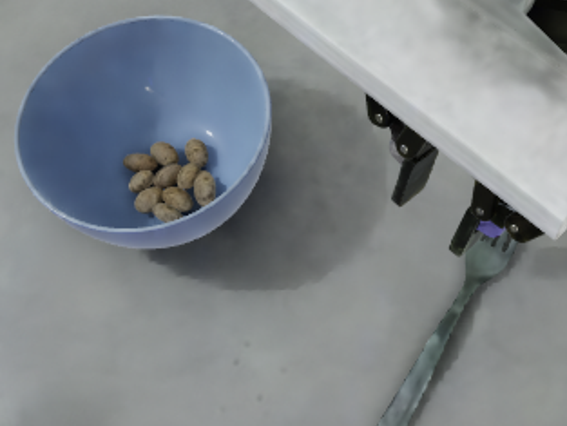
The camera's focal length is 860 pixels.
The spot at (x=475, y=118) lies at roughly 0.248 m from the camera.
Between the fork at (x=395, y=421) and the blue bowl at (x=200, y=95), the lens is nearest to the fork.
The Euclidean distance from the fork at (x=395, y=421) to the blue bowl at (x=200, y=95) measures 0.247 m.
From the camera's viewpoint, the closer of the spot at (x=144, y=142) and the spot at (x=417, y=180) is the spot at (x=417, y=180).
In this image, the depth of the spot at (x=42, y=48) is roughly 0.638 m.
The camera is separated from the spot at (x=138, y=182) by 0.554 m.
